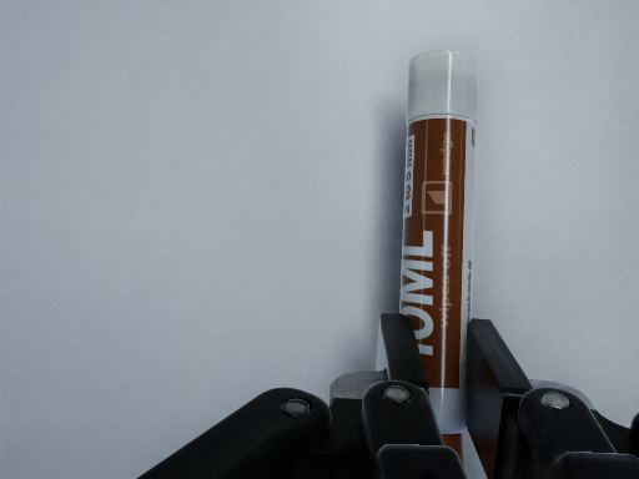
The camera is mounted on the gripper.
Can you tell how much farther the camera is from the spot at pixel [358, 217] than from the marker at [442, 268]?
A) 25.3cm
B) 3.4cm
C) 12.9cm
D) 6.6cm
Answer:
B) 3.4cm
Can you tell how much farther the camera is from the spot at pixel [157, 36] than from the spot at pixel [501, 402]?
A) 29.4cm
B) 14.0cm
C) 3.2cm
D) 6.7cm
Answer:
D) 6.7cm
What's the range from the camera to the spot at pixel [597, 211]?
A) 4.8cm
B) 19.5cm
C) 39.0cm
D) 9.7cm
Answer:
B) 19.5cm
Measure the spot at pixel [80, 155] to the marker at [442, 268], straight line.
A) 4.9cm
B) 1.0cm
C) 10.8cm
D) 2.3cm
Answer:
C) 10.8cm
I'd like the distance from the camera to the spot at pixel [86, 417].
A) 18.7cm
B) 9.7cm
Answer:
A) 18.7cm
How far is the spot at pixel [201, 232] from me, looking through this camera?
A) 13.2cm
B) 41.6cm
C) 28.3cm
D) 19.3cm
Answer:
D) 19.3cm
